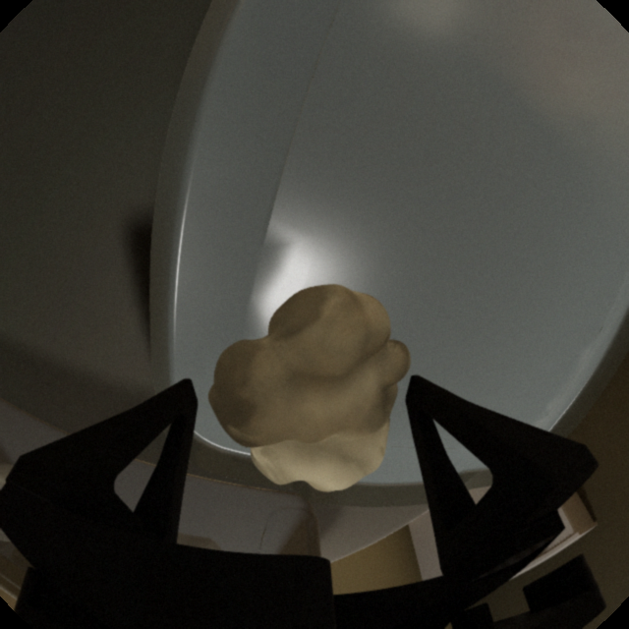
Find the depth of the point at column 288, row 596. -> 0.025m.
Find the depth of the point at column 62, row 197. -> 0.083m.
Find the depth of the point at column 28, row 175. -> 0.075m.
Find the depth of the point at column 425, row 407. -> 0.097m.
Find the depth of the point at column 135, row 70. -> 0.065m.
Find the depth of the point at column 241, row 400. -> 0.076m.
